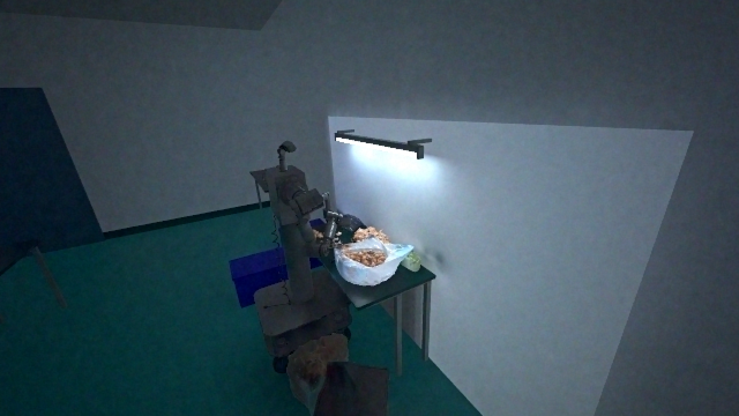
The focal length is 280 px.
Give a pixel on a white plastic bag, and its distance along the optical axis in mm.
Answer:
(367,275), 1547 mm

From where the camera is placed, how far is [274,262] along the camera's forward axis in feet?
8.41

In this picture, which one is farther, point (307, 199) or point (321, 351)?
point (321, 351)

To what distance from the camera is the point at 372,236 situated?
185.9cm

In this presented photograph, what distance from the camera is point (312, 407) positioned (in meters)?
1.48

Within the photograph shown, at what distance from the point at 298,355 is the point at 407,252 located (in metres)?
0.93

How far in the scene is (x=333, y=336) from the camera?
1826mm

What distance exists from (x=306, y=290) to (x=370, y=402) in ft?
2.68

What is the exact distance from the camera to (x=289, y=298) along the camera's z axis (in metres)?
2.00

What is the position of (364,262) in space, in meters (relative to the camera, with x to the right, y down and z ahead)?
(-0.031, 0.323, 1.647)

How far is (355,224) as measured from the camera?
2366mm

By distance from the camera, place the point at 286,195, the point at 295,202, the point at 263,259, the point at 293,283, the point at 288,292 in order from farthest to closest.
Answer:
1. the point at 263,259
2. the point at 288,292
3. the point at 293,283
4. the point at 286,195
5. the point at 295,202

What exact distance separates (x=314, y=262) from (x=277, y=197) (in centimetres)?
166.4

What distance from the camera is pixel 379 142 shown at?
5.503 feet

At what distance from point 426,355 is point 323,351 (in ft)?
2.36

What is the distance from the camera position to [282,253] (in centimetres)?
271.3

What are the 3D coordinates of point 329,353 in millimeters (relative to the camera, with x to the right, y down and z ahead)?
(-247, 897, 1730)

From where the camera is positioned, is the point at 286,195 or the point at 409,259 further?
the point at 409,259
